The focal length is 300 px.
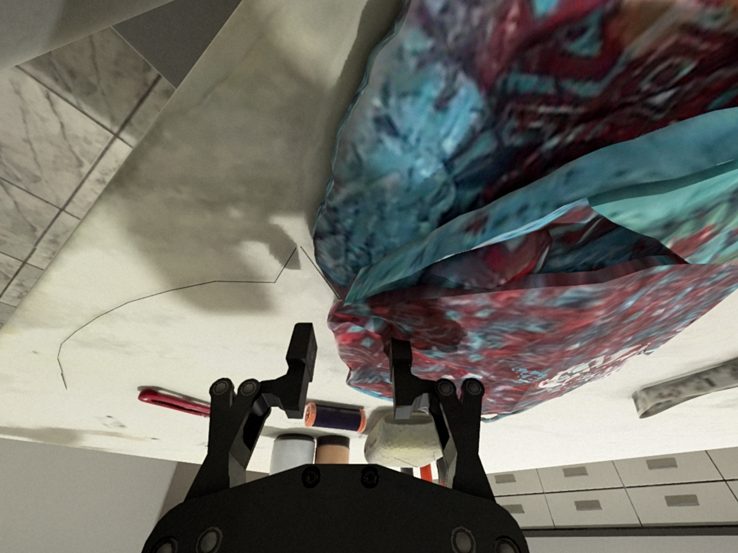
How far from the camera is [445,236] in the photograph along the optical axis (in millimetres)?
83

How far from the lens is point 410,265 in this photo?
88 millimetres

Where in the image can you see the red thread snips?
(151,397)

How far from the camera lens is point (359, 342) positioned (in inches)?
5.10

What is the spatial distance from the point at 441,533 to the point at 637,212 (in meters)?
0.086

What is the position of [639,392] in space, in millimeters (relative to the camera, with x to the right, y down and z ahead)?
(248, 106, 277)

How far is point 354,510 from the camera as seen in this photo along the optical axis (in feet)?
0.254

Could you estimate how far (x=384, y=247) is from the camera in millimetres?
97

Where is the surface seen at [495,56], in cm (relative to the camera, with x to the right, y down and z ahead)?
(3.0, -5.2, 7.0)

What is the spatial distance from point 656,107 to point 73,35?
0.279 metres

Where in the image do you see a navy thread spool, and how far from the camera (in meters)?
(325,417), 0.285 meters

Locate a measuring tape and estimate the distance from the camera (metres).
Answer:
(691, 387), 0.247 metres

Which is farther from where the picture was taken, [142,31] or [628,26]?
[142,31]

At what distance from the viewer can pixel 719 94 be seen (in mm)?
79

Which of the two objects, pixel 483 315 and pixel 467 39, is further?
pixel 483 315

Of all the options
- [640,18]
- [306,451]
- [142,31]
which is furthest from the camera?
[142,31]

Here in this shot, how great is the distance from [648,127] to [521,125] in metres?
0.039

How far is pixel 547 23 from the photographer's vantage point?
67 mm

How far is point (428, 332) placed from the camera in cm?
11.1

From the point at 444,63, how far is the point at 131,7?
0.856ft
